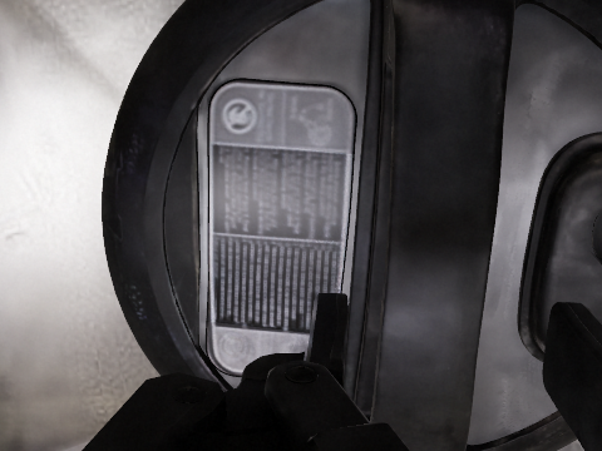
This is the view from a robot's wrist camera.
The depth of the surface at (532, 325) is 241 mm.
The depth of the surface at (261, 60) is 224 mm.
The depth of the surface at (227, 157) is 233 mm.
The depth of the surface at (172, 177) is 237 mm.
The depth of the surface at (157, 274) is 249 mm.
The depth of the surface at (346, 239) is 237 mm.
